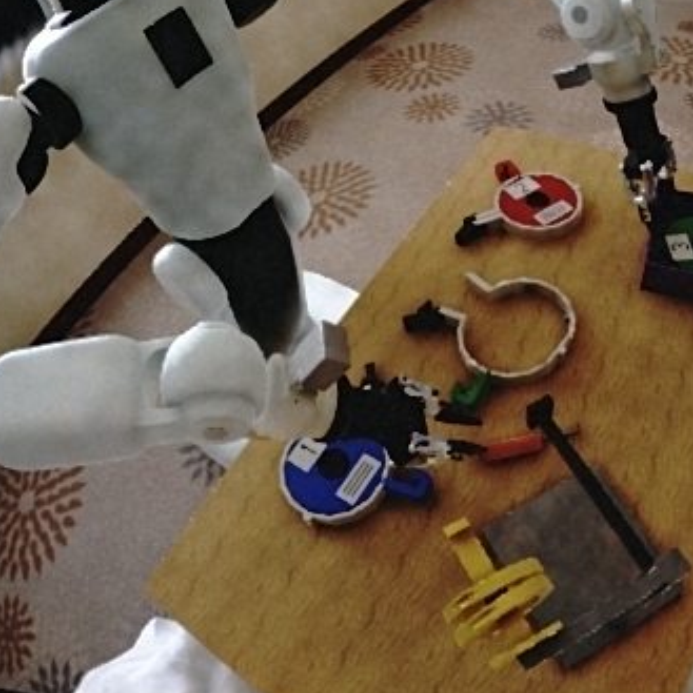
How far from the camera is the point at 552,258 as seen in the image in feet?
2.522

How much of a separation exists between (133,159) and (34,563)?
1.481m

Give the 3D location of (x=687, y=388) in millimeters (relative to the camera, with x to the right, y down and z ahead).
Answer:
(417, 53, 591)

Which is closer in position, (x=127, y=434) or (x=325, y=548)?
(x=127, y=434)

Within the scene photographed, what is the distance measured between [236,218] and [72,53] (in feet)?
1.112

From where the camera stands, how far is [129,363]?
1.487 ft

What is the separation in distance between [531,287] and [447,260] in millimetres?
147

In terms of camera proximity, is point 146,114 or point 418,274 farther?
point 418,274

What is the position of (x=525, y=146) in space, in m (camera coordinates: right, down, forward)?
(0.322, -0.369, 0.935)

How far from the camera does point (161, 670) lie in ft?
2.109

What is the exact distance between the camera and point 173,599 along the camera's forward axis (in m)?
0.635

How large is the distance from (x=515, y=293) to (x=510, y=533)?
0.344 metres

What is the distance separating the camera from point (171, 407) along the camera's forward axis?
17.30 inches

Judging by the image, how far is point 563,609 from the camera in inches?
19.42

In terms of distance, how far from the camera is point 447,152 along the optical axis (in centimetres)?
207.2

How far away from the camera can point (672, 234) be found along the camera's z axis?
695 millimetres

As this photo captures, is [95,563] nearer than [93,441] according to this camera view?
No
